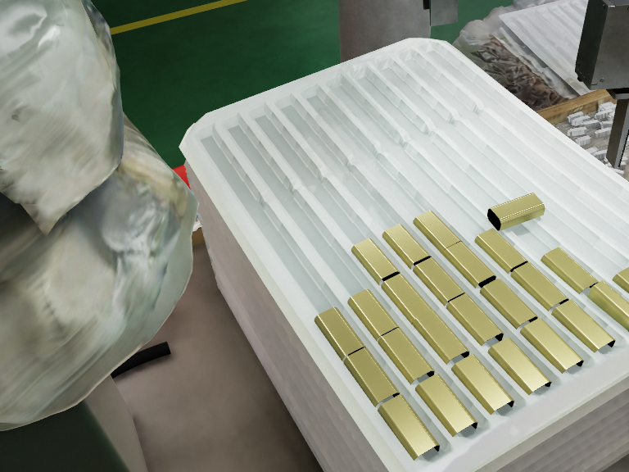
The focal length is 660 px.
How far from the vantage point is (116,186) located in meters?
0.418

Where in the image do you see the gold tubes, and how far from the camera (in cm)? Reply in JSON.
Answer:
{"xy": [509, 349], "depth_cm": 43.0}

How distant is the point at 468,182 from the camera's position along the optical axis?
1.846ft

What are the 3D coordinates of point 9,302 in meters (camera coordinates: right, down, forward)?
(-0.167, 0.036, 0.359)

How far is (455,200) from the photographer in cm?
54.9

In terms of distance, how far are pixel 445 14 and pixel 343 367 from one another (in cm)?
32.3

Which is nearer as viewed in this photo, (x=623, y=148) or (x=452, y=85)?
(x=452, y=85)

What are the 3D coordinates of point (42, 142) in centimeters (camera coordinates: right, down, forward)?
(-13.5, -4.7, 32.6)

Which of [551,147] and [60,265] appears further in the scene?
[551,147]

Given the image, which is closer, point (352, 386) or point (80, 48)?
point (80, 48)

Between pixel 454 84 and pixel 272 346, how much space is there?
30.7 cm

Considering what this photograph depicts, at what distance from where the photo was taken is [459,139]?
0.599 meters

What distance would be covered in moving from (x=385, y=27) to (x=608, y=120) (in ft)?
1.211

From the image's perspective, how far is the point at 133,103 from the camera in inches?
85.18

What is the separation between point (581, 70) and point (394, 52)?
0.186 metres

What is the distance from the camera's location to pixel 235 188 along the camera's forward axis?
57.0 cm

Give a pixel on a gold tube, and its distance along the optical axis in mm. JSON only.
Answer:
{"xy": [447, 239], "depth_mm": 502}

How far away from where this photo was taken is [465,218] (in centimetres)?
53.5

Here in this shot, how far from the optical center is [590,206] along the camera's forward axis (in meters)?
0.534
